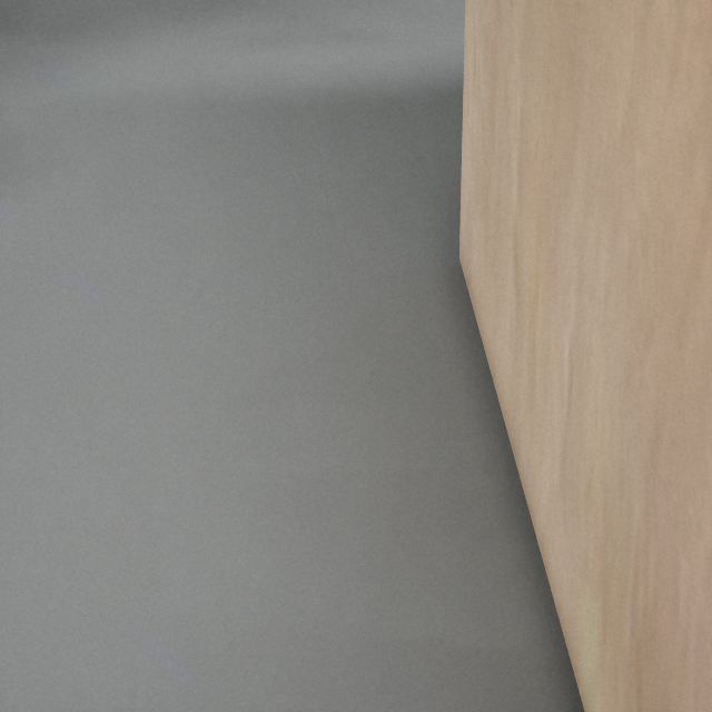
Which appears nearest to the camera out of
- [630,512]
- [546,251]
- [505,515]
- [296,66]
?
[630,512]

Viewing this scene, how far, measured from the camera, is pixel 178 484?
16.51 inches

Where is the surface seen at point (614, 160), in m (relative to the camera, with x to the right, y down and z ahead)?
(0.041, -0.031, 0.286)

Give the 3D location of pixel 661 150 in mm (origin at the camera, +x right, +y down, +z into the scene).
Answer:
(44, -30, 258)

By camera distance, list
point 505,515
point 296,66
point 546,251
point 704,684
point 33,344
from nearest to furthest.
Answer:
point 704,684 → point 546,251 → point 505,515 → point 33,344 → point 296,66

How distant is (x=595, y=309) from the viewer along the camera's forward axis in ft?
1.029

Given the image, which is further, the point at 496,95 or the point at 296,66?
the point at 296,66

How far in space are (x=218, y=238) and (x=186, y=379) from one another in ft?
0.165

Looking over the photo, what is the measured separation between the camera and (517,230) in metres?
0.378

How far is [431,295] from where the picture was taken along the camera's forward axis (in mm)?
459

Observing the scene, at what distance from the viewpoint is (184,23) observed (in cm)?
53.9

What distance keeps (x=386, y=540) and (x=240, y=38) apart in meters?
0.191

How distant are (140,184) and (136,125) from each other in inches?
0.99

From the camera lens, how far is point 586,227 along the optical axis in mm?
312

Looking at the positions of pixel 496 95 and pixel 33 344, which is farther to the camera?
pixel 33 344

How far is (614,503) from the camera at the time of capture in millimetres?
319

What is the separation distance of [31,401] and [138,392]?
0.026m

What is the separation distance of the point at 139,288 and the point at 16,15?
12.7 cm

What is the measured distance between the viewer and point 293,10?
54.2cm

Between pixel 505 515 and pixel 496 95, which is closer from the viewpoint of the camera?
pixel 496 95

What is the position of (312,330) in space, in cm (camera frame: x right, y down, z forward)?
(-1.1, -0.6, 45.2)

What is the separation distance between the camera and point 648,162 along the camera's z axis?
0.872 feet

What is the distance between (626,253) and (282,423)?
161 millimetres
